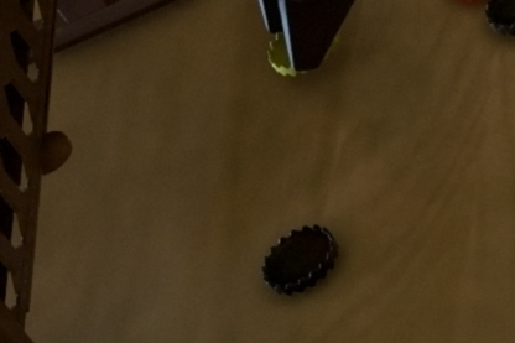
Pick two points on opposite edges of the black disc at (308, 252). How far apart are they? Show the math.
True size ≈ 3.2 cm
Opposite edges: (268, 284), (332, 234)
Apparent size = √((332 − 268)² + (284 − 234)²) = 81 px
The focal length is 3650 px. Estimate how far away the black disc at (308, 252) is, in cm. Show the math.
Distance = focal length × true size / apparent size = 3650 × 3.2 / 81 = 144.2 cm
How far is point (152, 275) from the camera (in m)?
1.483
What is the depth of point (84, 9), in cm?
162.0
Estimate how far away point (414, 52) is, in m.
1.507
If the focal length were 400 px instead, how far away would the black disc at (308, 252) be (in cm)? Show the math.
Distance = focal length × true size / apparent size = 400 × 3.2 / 81 = 15.8 cm
